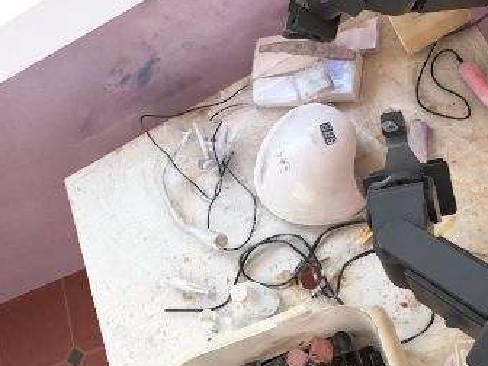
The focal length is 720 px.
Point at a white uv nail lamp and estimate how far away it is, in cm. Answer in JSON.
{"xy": [301, 141], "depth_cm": 106.2}
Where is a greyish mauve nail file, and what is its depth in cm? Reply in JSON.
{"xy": [295, 47], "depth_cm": 118.5}
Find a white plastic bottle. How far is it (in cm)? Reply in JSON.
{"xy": [262, 298], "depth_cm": 105.5}
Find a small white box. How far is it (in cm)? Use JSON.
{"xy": [314, 79], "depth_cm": 114.0}
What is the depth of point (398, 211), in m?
0.784
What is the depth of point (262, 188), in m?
1.124
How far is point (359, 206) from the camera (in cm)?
108.2
